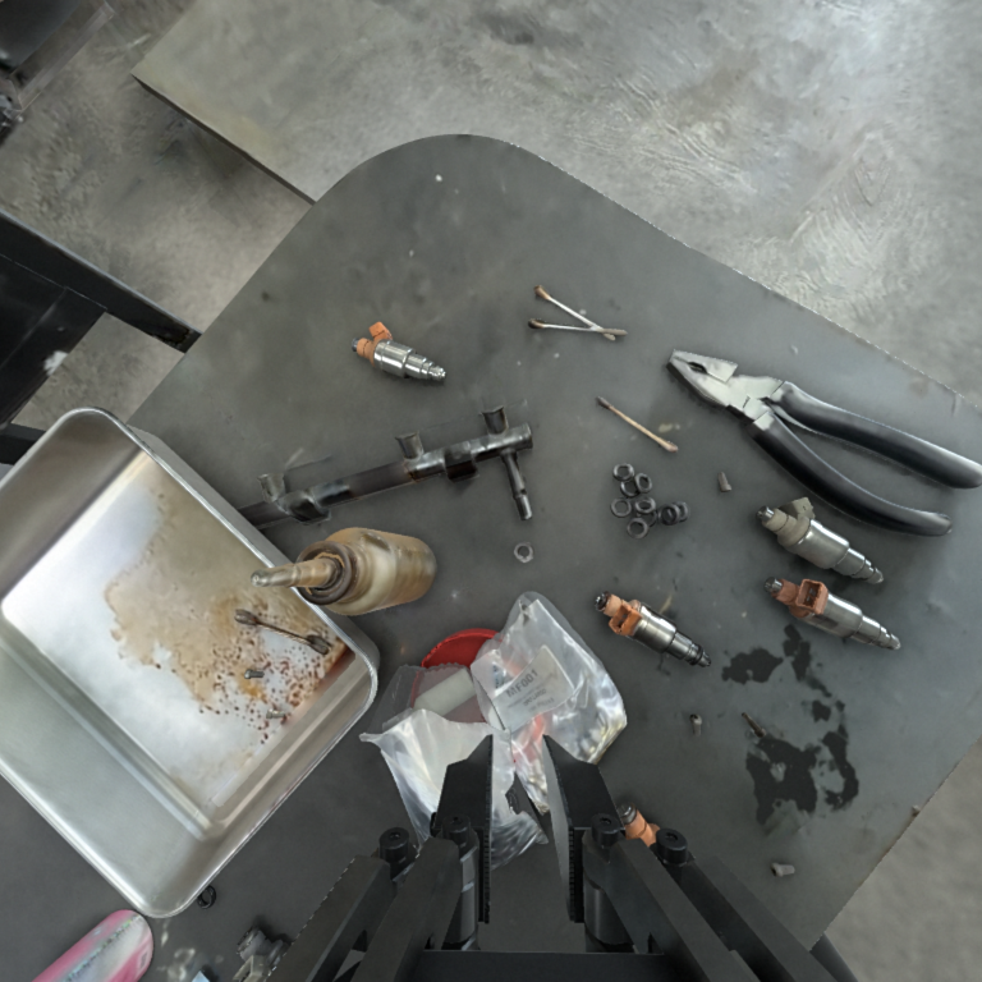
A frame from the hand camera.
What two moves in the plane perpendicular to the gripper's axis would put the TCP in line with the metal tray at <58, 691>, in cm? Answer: left by 32.4, down by 3.3
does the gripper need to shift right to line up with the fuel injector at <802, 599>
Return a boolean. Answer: True
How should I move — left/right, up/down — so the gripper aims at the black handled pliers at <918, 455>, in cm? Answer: right by 25.1, up by 12.6
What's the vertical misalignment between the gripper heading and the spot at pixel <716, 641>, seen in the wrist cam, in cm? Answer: up by 0.8
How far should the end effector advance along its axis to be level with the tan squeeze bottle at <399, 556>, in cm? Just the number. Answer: 6.7
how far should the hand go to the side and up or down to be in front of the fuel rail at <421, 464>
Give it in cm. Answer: left by 6.2, up by 12.8
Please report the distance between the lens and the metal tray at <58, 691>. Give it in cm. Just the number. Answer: 28.9
